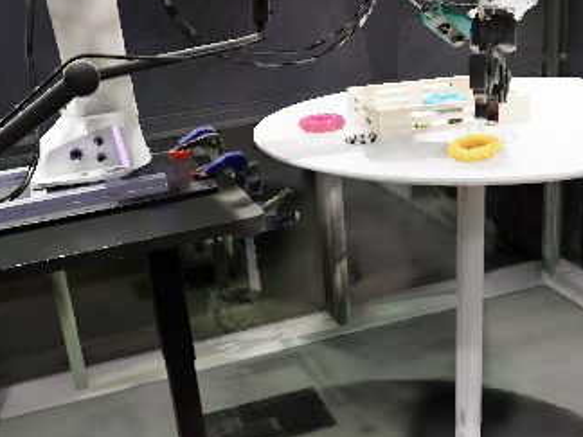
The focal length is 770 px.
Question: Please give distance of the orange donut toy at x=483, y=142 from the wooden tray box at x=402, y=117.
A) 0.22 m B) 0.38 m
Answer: A

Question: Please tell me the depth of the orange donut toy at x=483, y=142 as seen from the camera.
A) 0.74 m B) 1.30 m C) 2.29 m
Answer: B

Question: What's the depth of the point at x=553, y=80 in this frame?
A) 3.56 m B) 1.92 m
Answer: B

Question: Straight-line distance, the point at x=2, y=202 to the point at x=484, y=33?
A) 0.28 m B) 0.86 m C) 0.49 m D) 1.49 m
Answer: B

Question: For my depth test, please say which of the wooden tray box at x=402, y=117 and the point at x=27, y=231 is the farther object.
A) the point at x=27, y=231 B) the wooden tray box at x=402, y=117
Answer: B

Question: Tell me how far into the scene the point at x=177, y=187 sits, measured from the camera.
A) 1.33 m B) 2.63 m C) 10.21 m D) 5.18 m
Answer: A

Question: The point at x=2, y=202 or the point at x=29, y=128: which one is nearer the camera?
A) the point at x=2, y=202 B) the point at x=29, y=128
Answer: B

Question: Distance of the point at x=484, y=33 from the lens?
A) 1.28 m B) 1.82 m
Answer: A

